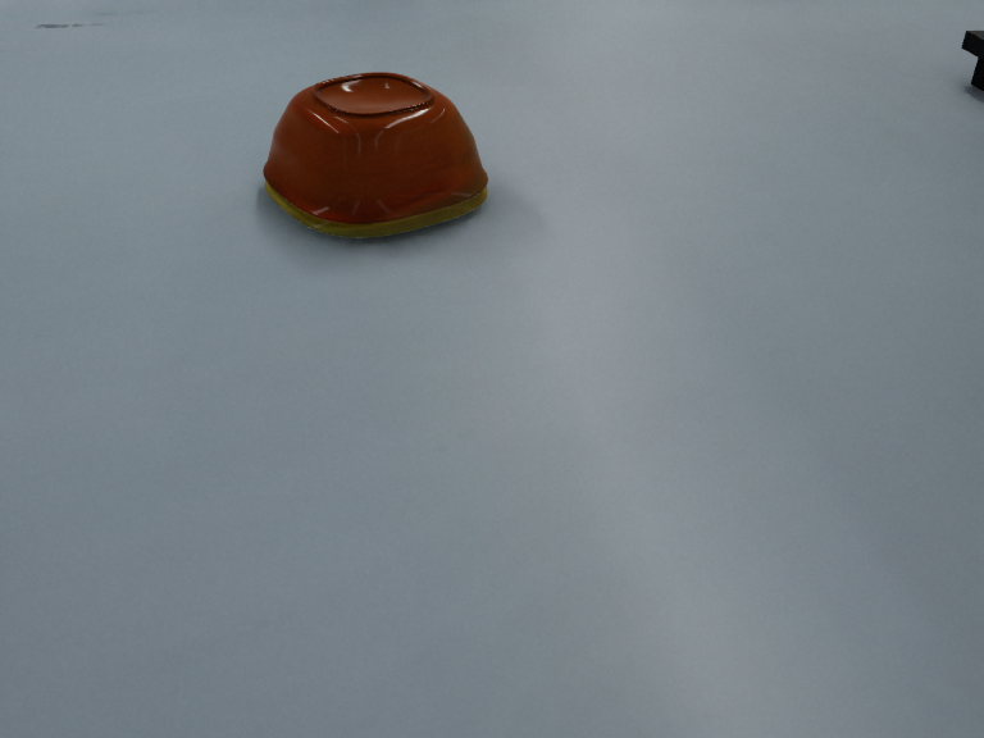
[request] Exceeds 49 mm in width: the small orange dish at 374,141? Yes or no?
[reply] Yes
[request] Estimate how far the small yellow dish at 329,226 lies from the small orange dish at 374,141 in the physical scene. (Unit: millimetres)
[reply] The straight-line distance between the small orange dish at 374,141 and the small yellow dish at 329,226 is 42 mm.
